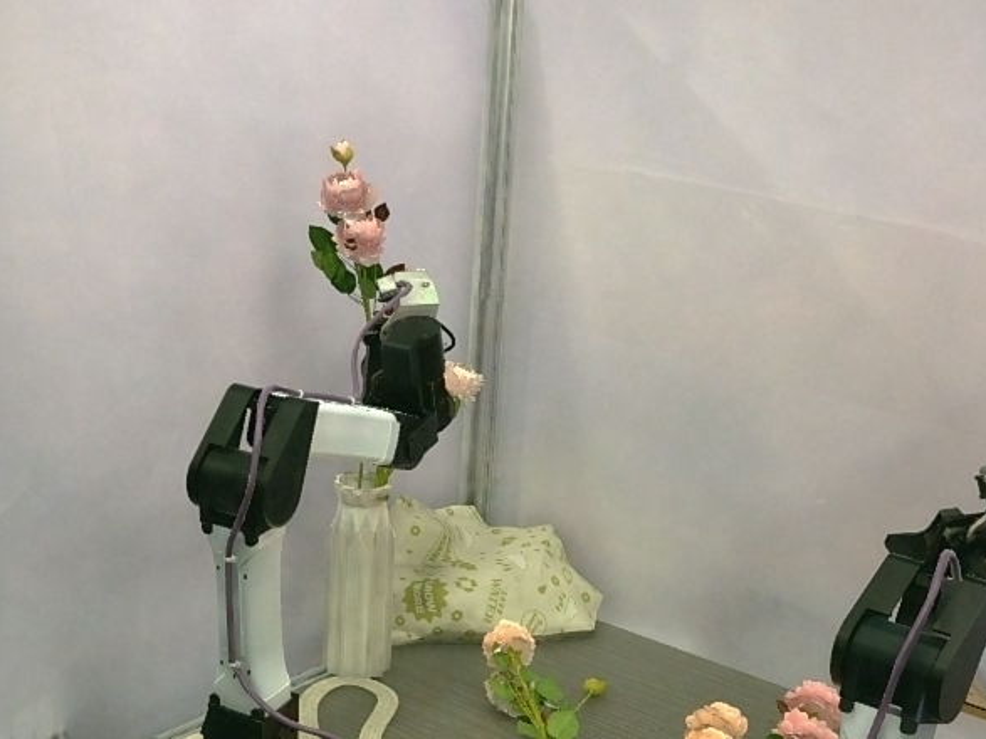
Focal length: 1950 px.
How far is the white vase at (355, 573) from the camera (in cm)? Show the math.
Physical size: about 8.2 cm
Edge pixels: (326, 573), (394, 575)
Size in the image = sqrt((394 - 326)^2 + (575 - 573)^2) = 68 px
Depth = focal length * physical size / size in the image = 1950 * 8.2 / 68 = 235.1 cm
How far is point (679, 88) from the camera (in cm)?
237.7
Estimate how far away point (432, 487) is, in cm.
261.7
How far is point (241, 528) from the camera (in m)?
1.839
